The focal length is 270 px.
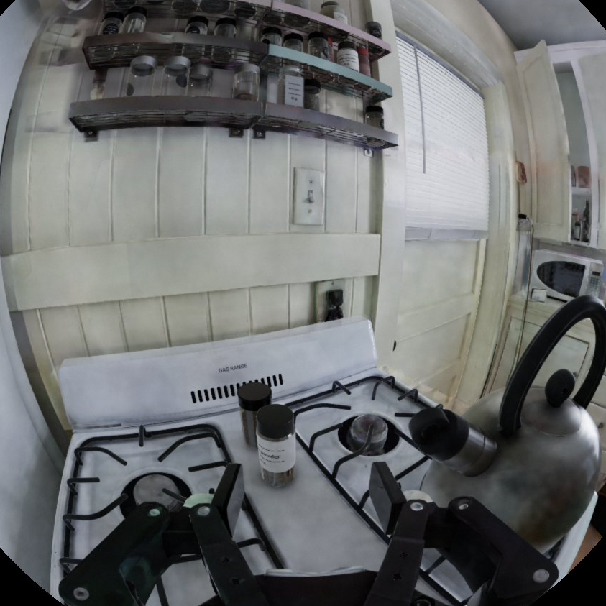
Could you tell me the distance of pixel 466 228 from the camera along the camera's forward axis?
98.7cm

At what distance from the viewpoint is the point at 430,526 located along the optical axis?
0.241 ft

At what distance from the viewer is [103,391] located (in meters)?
0.335

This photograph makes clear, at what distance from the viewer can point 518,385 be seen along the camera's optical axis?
14.4 cm

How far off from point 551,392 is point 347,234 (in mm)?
490

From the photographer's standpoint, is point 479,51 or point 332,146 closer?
point 332,146

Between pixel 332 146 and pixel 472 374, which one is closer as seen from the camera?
pixel 332 146

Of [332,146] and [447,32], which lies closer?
[332,146]

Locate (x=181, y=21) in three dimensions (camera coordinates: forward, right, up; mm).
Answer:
(283, -231, 529)

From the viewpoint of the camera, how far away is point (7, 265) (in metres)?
0.266

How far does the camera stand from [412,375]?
44.02 inches

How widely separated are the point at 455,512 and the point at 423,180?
3.084 ft

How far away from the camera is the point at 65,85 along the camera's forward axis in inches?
9.11

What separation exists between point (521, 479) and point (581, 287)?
1551 millimetres

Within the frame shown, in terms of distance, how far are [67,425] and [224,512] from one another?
588mm

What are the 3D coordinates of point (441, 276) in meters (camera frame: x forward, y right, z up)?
(1.036, 0.576, 0.102)

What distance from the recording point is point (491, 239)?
1141 mm
